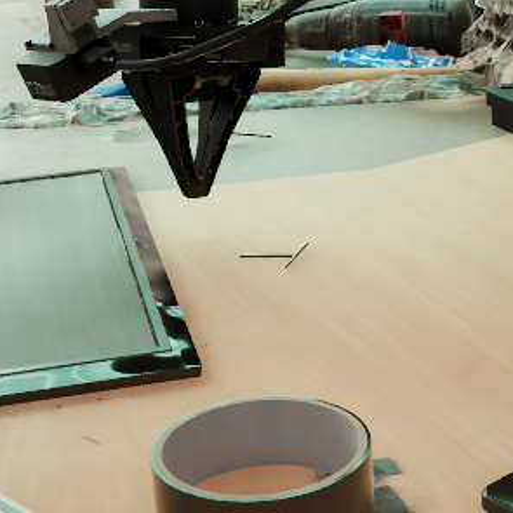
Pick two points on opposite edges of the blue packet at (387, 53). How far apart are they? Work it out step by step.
Real span: about 9.4 cm
Endpoints: (334, 53), (438, 53)
Span in the image = 438 - 334 = 104 px
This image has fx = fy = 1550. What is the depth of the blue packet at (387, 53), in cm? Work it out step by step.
Depth = focal length * real span / span in the image = 1550 * 9.4 / 104 = 140.1 cm
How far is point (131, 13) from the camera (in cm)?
84.1
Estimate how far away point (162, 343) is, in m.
0.736
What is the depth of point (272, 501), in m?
0.557
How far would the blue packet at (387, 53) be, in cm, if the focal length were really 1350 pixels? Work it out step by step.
Depth = focal length * real span / span in the image = 1350 * 9.4 / 104 = 122.0 cm
